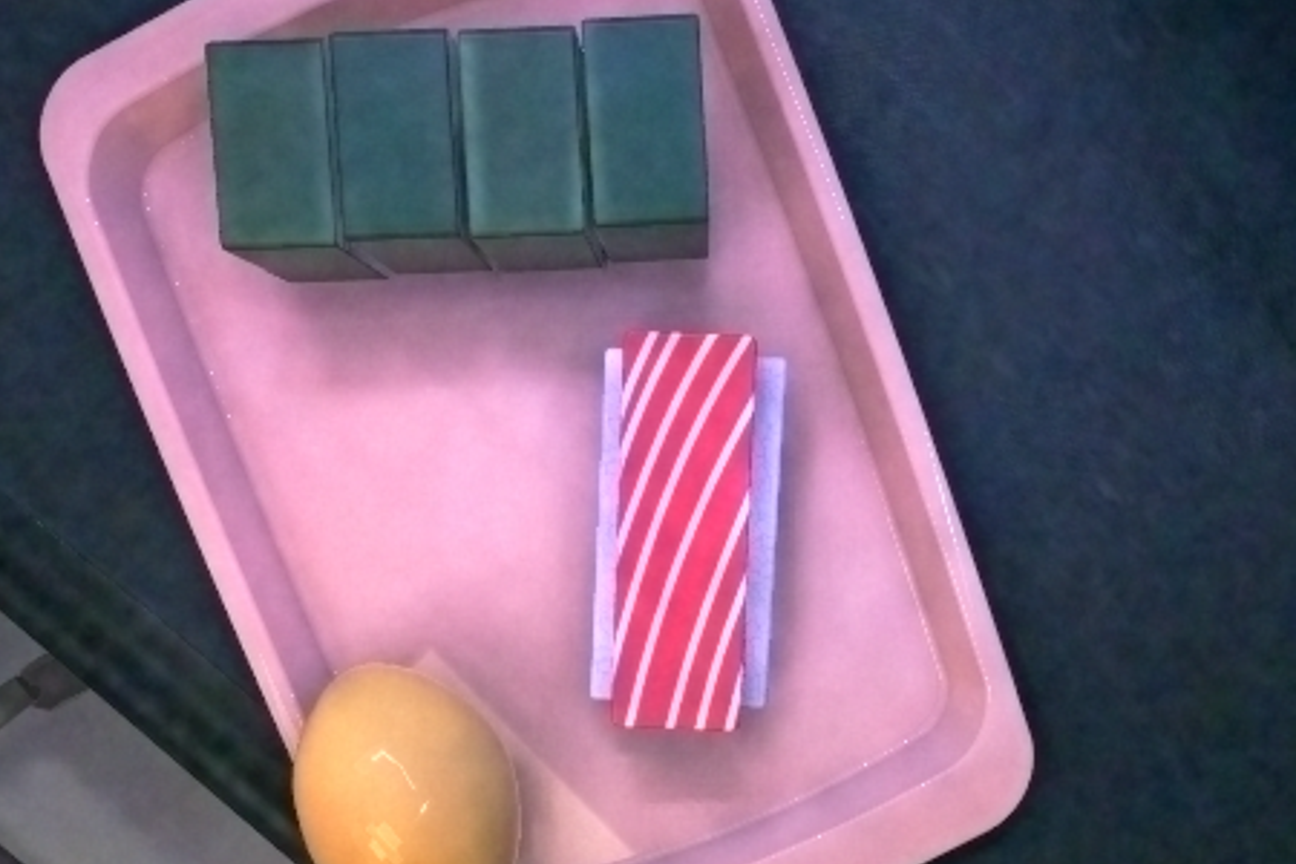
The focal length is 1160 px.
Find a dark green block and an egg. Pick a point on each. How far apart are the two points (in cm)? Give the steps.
Dark green block: at (655, 148), depth ≈ 20.9 cm
Egg: at (384, 796), depth ≈ 21.5 cm
Offset across the image ≈ 12.9 cm
Depth offset = 21.5 - 20.9 = 0.6 cm
Total distance = √(offset across the image² + depth offset²) = √(12.9² + 0.6²) = 12.9 cm
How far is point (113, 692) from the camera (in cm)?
25.9
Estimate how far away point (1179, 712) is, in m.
0.261
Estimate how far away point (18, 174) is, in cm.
24.7
